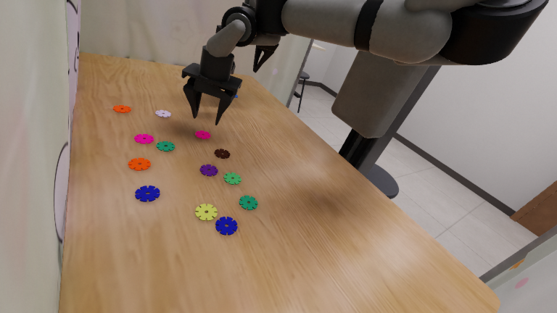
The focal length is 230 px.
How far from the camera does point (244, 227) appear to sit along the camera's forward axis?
359mm

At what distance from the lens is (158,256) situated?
283 millimetres

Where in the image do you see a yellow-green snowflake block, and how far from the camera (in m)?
(209, 210), 0.360 m

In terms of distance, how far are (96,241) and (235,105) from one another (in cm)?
51.3

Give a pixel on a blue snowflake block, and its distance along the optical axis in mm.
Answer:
(143, 195), 344 mm

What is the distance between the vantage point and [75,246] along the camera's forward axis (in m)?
0.26

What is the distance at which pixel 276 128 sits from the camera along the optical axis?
673 millimetres

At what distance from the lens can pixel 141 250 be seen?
28.3 cm

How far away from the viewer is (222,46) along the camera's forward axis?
0.39 metres

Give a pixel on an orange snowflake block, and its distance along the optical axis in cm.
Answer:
(138, 167), 38.5 cm

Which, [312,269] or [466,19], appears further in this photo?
[312,269]

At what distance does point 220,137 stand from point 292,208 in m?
0.24

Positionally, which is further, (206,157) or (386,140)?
(386,140)

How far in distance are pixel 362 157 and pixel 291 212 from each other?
0.47 metres

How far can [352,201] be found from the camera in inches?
19.89

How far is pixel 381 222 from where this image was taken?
18.84 inches

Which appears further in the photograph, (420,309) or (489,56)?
(420,309)

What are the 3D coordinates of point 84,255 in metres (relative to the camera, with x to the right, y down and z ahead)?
(-0.216, 0.110, 0.259)

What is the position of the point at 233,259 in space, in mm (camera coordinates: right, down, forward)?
(-61, 138, 311)

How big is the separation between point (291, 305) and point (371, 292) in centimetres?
13.1
